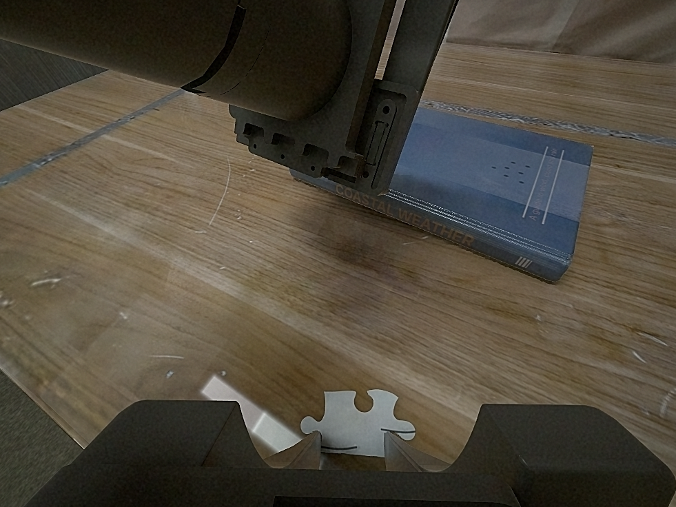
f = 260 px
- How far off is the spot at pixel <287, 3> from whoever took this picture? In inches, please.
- ~2.9 inches
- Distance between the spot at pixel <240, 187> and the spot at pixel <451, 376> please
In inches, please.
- ~9.7 inches
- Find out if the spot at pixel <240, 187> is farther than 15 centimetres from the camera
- yes
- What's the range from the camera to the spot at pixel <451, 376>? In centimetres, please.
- ~15.7 centimetres
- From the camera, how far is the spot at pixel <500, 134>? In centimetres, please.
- ~27.3 centimetres
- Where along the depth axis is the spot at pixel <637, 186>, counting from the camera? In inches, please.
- ~9.9 inches
